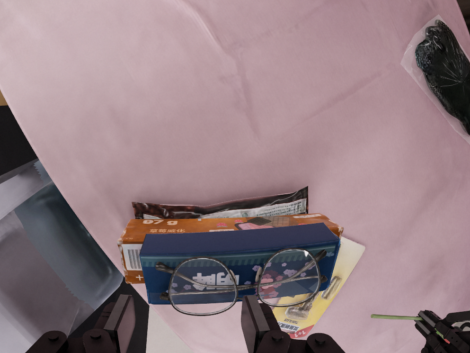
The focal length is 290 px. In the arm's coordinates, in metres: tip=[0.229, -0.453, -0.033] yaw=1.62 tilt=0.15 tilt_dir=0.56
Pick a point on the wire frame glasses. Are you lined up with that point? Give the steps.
Wire frame glasses: at (291, 285)
Where the gripper would land: (182, 255)
Gap right in the picture ~ 0.083 m
Gap up in the picture ~ -0.022 m
Picture right, in the arm's axes = (cos(yaw), sin(yaw)) = (cos(1.62), sin(1.62)) = (-0.049, 0.999)
Picture up, in the arm's axes = (-sin(yaw), cos(yaw)) = (-0.999, -0.049)
Move = gap right * picture right + gap up * picture up = 0.083 * (-0.049, 0.999) + (-0.022) * (-0.999, -0.049) = (0.018, 0.084) m
Target = tip + move = (0.229, -0.453) + (0.018, 0.084) = (0.247, -0.369) m
Length of the move = sqrt(0.018**2 + 0.084**2) = 0.086 m
Lined up (within 0.02 m)? 0.086 >= 0.02, so no
